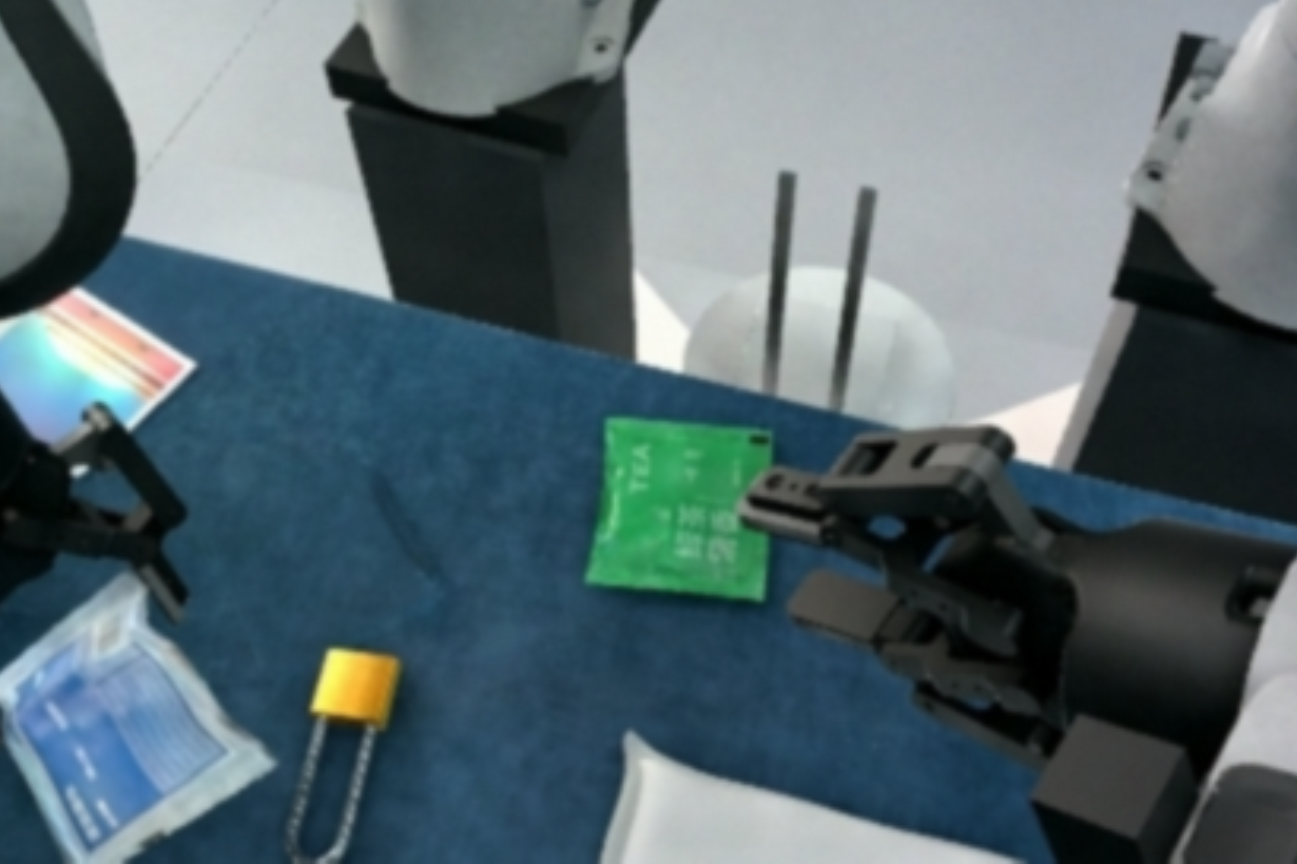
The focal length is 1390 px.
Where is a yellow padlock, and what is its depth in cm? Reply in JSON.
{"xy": [362, 688], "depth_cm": 64.9}
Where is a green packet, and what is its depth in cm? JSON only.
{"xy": [650, 504], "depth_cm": 70.4}
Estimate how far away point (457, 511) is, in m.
0.72
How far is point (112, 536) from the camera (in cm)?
57.6
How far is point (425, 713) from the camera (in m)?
0.65
